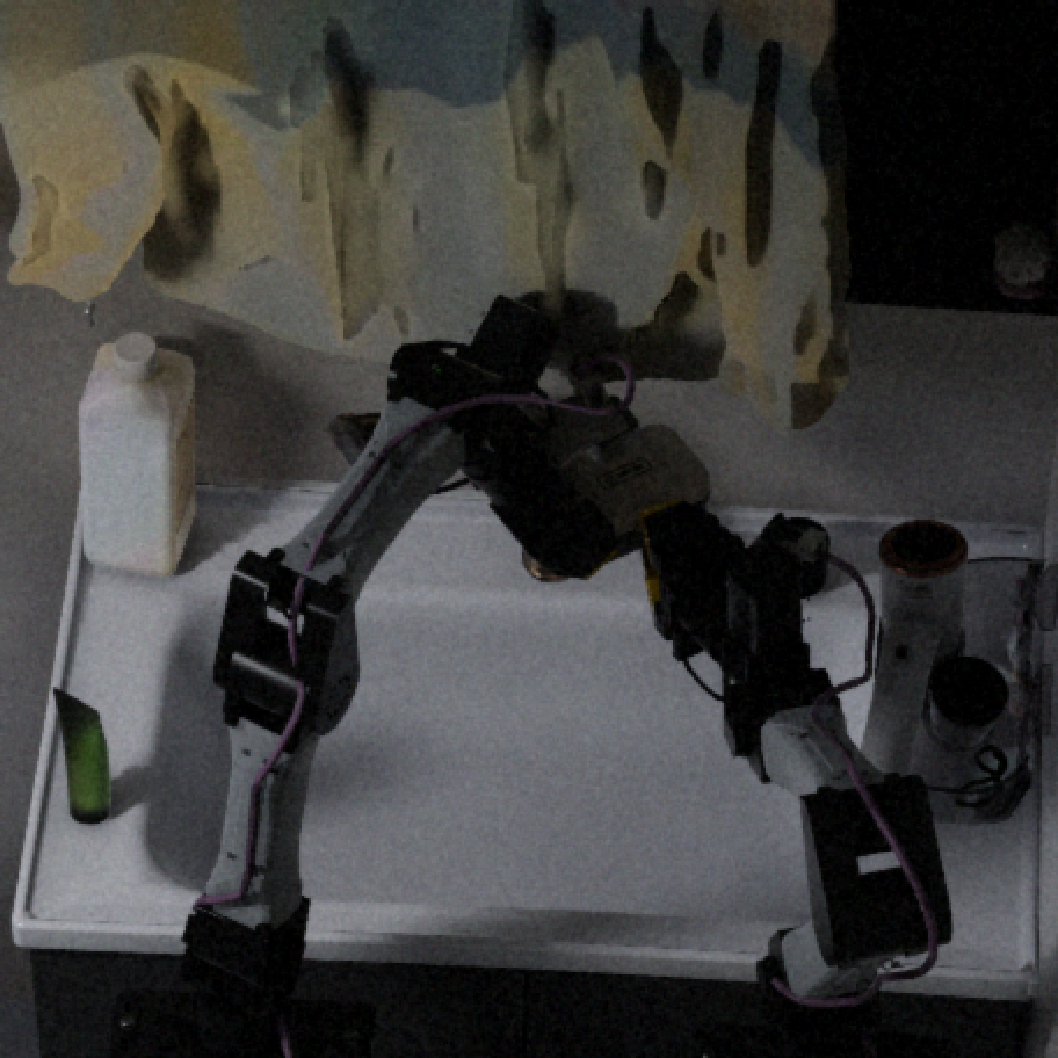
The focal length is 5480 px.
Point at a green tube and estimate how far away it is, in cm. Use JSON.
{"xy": [89, 738], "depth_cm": 438.2}
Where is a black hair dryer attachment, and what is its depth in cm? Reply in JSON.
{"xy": [973, 671], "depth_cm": 445.5}
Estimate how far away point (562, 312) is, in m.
4.27
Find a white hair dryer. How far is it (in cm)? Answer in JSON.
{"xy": [922, 634], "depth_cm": 439.3}
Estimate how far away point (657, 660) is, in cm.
467.5
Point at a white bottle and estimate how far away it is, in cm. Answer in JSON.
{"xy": [140, 488], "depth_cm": 453.6}
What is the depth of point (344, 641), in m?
4.04
